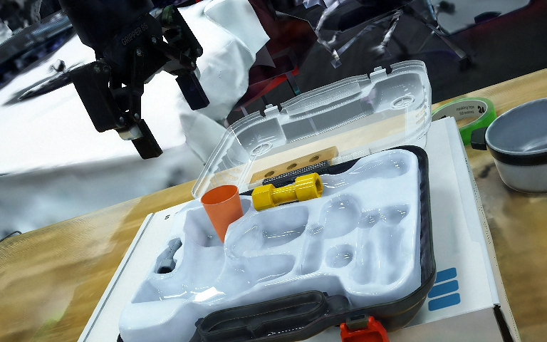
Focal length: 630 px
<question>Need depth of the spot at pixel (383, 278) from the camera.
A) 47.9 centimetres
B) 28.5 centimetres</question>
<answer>A)</answer>
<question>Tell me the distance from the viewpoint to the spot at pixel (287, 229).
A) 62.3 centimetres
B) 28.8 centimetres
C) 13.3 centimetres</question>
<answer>A)</answer>
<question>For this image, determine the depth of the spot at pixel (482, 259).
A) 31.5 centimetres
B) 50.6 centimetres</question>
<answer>B)</answer>
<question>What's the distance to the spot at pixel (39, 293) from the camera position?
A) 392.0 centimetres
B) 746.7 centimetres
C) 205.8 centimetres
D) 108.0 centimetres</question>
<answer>D)</answer>
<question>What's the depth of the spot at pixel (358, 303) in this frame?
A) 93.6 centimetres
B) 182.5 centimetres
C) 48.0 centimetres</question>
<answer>C)</answer>
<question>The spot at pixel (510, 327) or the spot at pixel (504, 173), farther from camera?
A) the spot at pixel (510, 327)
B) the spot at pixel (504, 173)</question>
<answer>B)</answer>
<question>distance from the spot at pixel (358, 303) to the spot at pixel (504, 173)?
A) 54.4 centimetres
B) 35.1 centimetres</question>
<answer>B)</answer>
